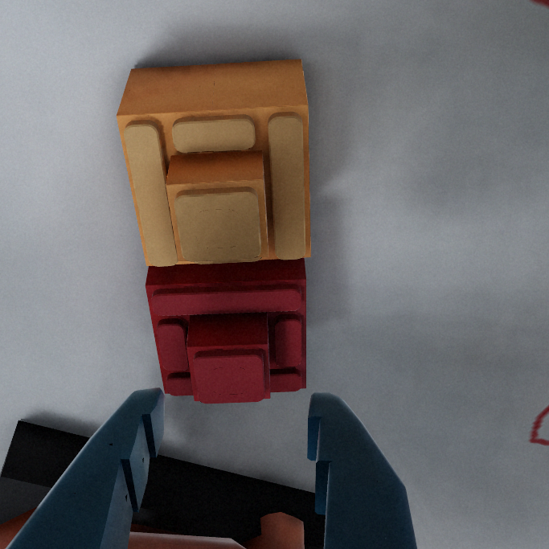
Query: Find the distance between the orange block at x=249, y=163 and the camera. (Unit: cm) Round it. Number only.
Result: 12
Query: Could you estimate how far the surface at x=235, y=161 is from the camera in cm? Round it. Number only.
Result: 12
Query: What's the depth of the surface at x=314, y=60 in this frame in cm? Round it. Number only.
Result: 13
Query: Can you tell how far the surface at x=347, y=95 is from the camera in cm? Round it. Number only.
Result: 14
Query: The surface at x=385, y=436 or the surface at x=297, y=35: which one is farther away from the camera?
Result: surface at x=385, y=436
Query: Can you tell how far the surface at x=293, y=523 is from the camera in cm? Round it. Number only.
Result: 20
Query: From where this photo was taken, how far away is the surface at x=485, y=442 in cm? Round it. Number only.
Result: 21
